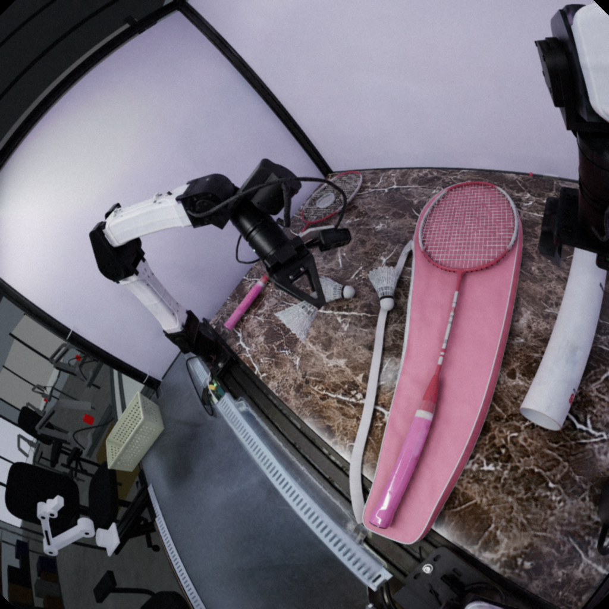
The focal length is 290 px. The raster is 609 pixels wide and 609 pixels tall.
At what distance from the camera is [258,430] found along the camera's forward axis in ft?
1.792

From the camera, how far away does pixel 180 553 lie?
0.450 meters

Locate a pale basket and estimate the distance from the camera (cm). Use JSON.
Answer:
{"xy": [143, 435], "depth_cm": 70.0}

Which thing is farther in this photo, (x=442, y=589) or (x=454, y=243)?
(x=454, y=243)

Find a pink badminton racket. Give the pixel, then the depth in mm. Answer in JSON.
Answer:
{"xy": [416, 429], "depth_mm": 330}

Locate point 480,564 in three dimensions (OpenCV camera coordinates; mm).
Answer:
(222, 328, 209)

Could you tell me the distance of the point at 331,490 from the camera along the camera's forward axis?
0.394 metres

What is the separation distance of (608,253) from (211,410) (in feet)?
2.496

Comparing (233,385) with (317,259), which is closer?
(233,385)

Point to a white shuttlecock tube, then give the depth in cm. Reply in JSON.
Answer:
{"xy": [577, 325], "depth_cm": 25.0}

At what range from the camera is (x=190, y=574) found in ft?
1.318

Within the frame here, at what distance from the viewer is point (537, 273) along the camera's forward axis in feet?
1.235

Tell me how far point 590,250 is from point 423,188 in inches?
22.14

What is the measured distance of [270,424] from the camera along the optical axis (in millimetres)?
542

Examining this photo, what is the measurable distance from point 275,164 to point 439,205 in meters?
0.363

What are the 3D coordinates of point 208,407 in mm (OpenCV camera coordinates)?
(-245, 261, 678)

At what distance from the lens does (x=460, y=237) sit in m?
0.482

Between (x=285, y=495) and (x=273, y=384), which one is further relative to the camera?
(x=273, y=384)

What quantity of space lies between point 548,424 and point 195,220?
0.586 meters

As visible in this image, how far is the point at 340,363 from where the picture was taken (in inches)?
20.94
